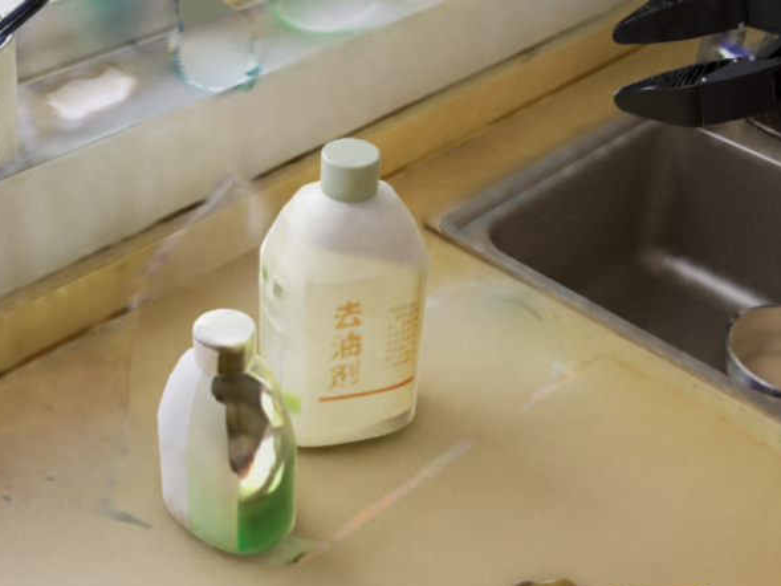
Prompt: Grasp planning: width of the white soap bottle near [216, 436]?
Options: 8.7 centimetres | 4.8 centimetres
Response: 8.7 centimetres

